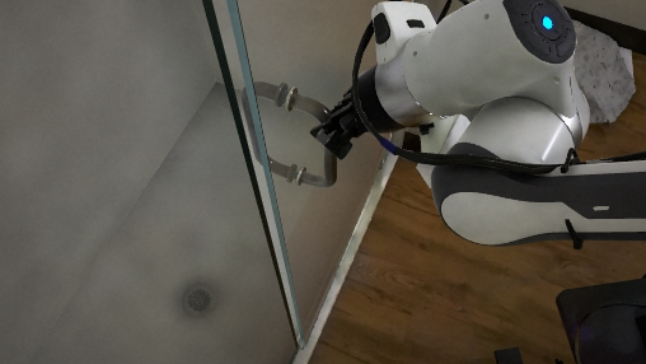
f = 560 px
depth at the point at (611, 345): 94 cm
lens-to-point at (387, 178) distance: 194 cm
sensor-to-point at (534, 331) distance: 169 cm
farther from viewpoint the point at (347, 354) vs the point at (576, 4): the point at (576, 4)
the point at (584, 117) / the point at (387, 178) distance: 144 cm
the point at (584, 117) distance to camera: 50 cm
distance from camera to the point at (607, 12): 212 cm
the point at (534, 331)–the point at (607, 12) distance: 127 cm
